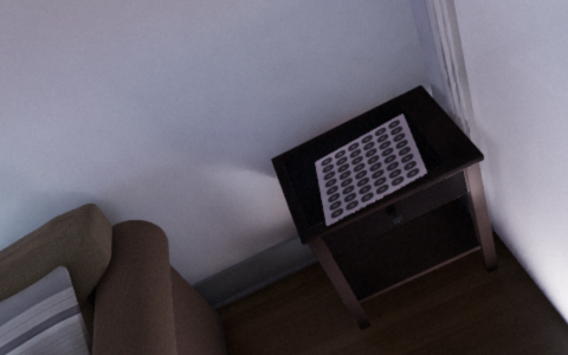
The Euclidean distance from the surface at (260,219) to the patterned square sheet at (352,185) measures 0.6 m.
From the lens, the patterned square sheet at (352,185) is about 1.5 m away.
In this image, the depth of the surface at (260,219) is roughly 2.0 m.
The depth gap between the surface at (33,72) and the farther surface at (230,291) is 0.8 m.
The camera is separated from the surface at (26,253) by 1.5 m.
